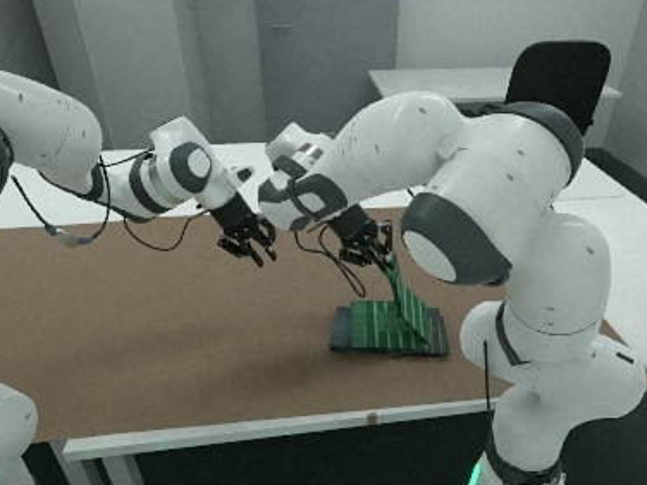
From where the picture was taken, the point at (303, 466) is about 167.2 centimetres away.
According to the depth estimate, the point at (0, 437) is 61.8 centimetres from the camera.
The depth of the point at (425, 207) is 46.5 centimetres.
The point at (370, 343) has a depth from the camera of 105.2 centimetres.
